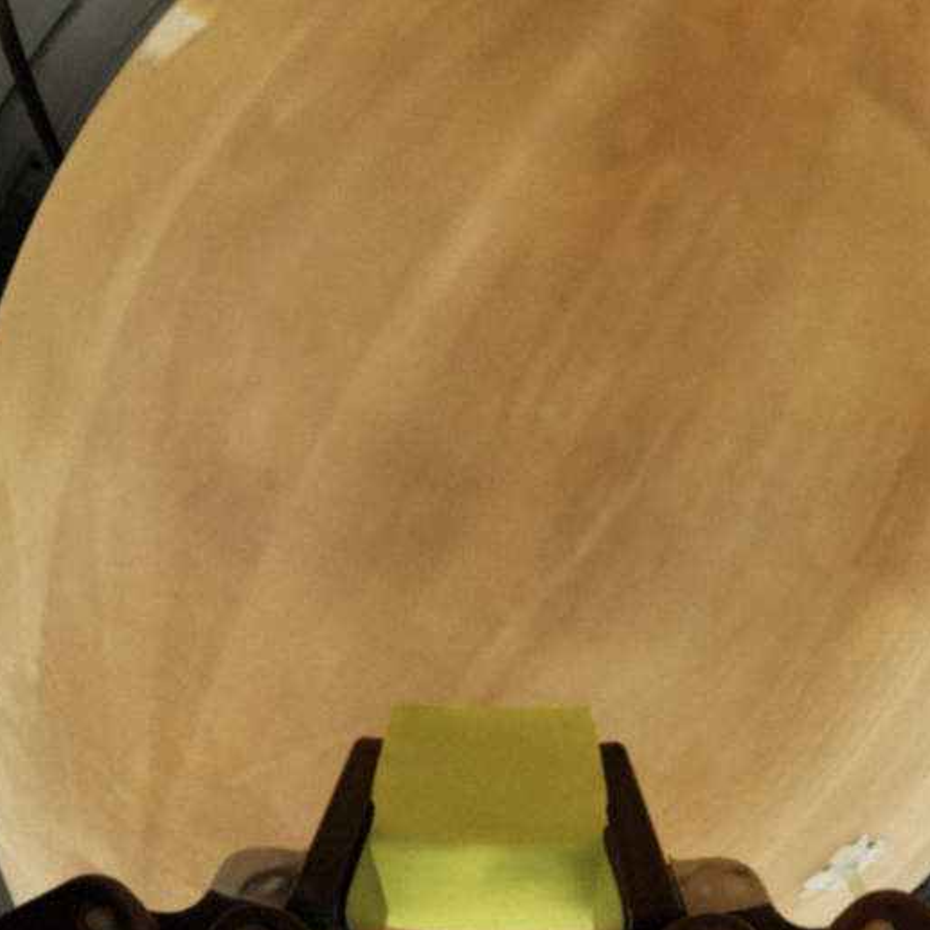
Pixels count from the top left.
<question>Determine the left-right offset of the white peg stand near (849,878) from the fingertips.
A. left: 6.9 inches B. right: 6.9 inches</question>
<answer>B. right: 6.9 inches</answer>
<question>How much farther forward along the gripper's pointing direction is the white peg stand than the fingertips?
A. 1.8 inches B. 0.9 inches C. 3.7 inches</question>
<answer>A. 1.8 inches</answer>
<question>In the wrist image, what vertical offset does the white peg stand have from the end effector's pointing axis?
A. up: 6.6 inches B. down: 6.6 inches</question>
<answer>B. down: 6.6 inches</answer>
